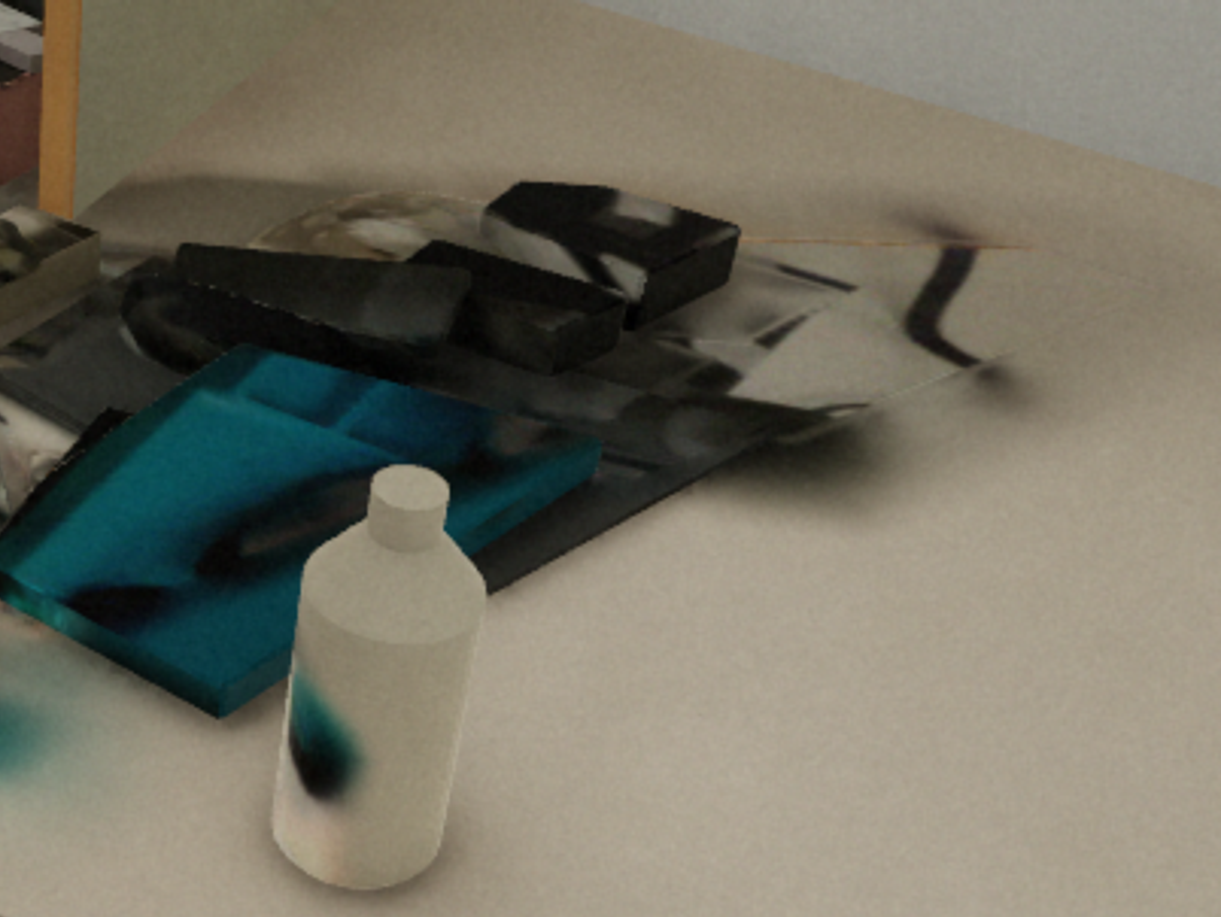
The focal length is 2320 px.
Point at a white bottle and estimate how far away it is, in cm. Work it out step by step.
Location: (359, 678)
Opposite edges: (288, 693), (464, 720)
Apparent size = √((464 − 288)² + (720 − 693)²) = 178 px
Actual size ≈ 5.3 cm
Distance = focal length × actual size ÷ apparent size = 2320 × 5.3 ÷ 178 = 69.1 cm
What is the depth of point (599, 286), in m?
0.974
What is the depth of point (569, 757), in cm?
77.9
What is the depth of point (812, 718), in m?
0.812
